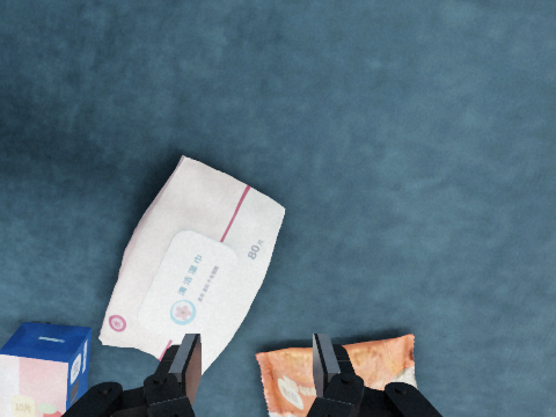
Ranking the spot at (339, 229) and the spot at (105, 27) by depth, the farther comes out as the spot at (339, 229).
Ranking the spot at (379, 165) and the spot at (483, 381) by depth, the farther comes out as the spot at (483, 381).
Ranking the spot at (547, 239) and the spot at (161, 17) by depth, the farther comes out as the spot at (547, 239).
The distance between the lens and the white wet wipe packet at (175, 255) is 338 mm.
